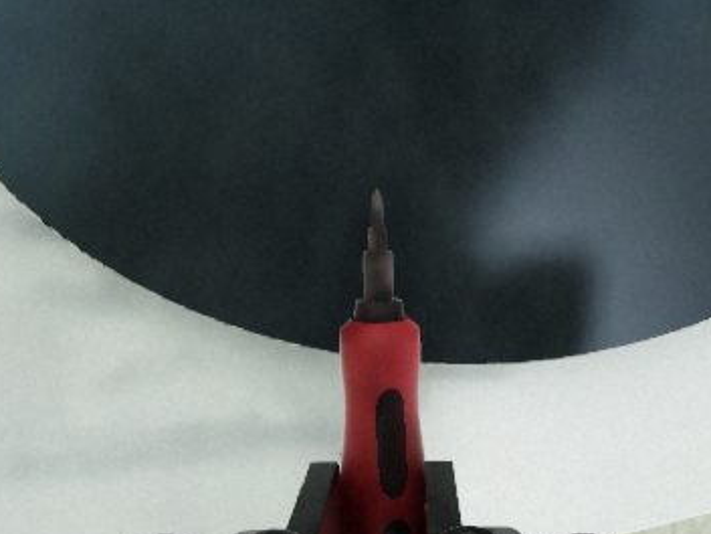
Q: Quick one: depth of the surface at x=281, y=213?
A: 0.187 m.
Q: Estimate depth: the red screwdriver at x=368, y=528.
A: 0.147 m.
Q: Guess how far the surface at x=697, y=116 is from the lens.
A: 0.174 m.
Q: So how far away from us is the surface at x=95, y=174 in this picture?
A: 0.190 m.
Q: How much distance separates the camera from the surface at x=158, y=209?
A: 0.190 m.
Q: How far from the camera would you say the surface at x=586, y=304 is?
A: 0.184 m.
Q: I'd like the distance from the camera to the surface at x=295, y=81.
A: 0.182 m.
